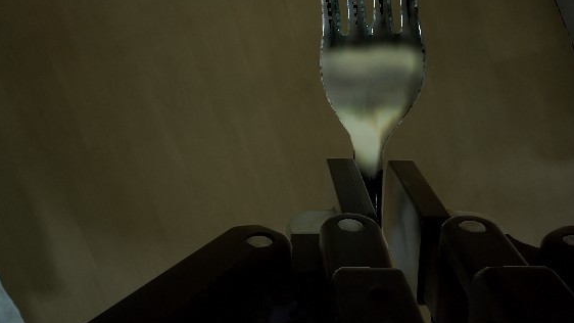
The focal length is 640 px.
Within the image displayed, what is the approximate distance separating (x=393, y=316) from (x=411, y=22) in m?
0.09

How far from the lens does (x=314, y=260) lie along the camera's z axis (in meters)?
0.12

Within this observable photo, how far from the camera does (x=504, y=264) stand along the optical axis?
0.372ft

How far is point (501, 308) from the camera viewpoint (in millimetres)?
97

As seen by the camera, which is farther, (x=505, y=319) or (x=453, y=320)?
(x=453, y=320)

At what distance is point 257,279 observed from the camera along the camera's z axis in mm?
112

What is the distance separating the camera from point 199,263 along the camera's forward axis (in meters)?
0.11

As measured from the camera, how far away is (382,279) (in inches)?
3.93

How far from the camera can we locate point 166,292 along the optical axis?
10.2 cm

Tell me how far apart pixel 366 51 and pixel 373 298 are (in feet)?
0.29

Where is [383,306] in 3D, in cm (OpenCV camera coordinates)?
(1.4, 2.1, 9.3)

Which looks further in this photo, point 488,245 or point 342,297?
point 488,245

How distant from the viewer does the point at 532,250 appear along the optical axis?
0.13 m

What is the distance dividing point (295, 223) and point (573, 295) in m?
0.06

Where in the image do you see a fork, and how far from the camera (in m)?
[382,74], 0.167 m

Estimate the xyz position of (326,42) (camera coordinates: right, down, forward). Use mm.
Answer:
(10, -31, 169)

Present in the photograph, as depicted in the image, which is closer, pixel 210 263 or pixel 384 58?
pixel 210 263
